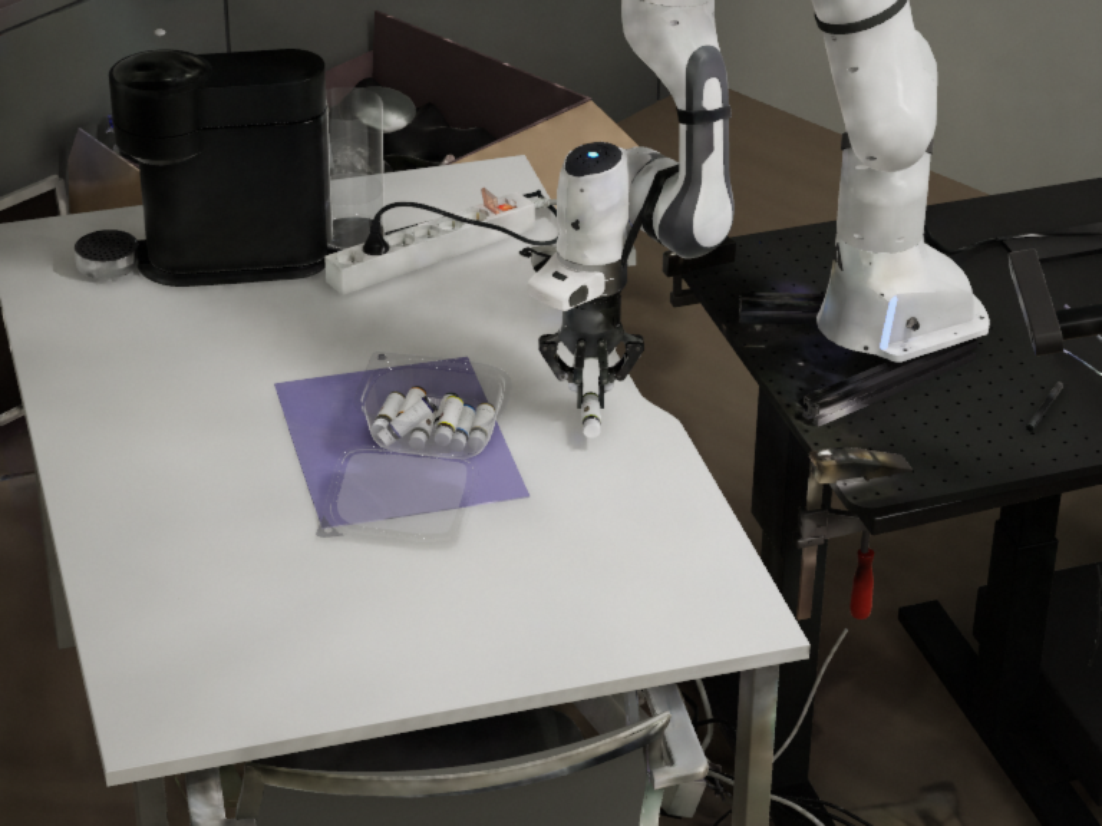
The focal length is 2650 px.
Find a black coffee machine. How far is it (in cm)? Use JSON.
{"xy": [180, 125], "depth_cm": 353.0}
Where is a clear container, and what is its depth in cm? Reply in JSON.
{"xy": [349, 141], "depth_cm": 360.1}
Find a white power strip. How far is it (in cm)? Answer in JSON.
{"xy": [446, 244], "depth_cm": 372.0}
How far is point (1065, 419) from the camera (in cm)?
336.2
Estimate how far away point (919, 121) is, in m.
3.166
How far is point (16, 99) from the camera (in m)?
4.370
